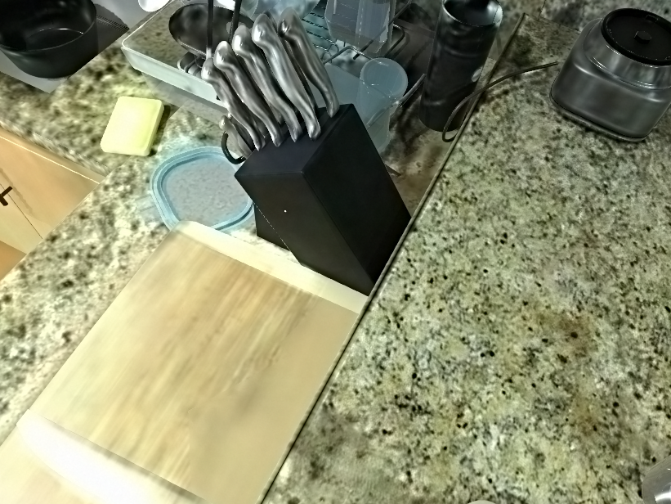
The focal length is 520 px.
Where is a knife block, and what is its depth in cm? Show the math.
Location: (328, 186)
Edges: (244, 190), (366, 128)
Apparent size = √((366 - 244)² + (190 - 128)²) = 137 px
Actual size ≈ 16.8 cm
Distance from the camera = focal length · actual size / apparent size = 520 · 16.8 / 137 = 63.8 cm
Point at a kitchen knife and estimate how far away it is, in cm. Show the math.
Location: (227, 89)
Edges: (203, 63), (263, 145)
Apparent size = √((263 - 203)² + (145 - 63)²) = 102 px
Actual size ≈ 11.4 cm
Distance from the camera = focal length · actual size / apparent size = 520 · 11.4 / 102 = 58.1 cm
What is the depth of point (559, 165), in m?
0.751
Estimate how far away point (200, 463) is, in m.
0.583
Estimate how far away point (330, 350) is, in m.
0.668
